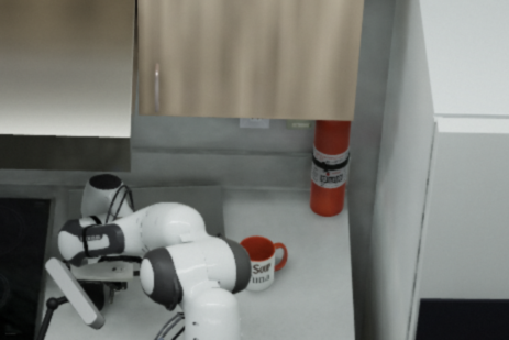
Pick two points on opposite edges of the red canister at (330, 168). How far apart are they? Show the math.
True size ≈ 8.1 cm
Edges: (312, 167), (347, 169)
Size in pixels = √((347 - 312)² + (169 - 167)²) = 35 px
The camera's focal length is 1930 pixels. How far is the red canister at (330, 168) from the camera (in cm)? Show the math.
Distance from the camera = focal length · true size / size in pixels = 1930 · 8.1 / 35 = 446.7 cm
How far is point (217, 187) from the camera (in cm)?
456.2
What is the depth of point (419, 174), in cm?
372.7
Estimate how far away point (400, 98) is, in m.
4.076
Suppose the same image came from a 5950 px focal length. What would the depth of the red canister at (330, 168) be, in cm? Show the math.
Distance from the camera = focal length · true size / size in pixels = 5950 · 8.1 / 35 = 1377.0 cm
